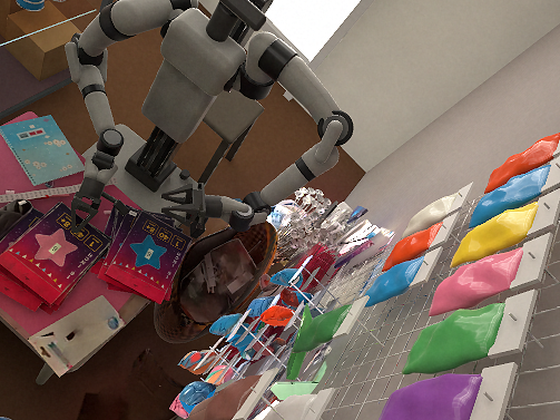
the balloon packet seen at (41,259) depth from viewpoint = 1.26 meters
depth order the point at (36,299) vs the point at (218,160) - farther = the point at (218,160)
the point at (440,417) range from camera = 0.55 meters
estimated depth of the point at (160,95) = 1.43 meters
the point at (216,19) z-depth = 1.20 meters
Euclidean the balloon packet seen at (41,259)–the point at (218,160) = 0.99 meters
the point at (25,195) range from camera = 1.32 meters
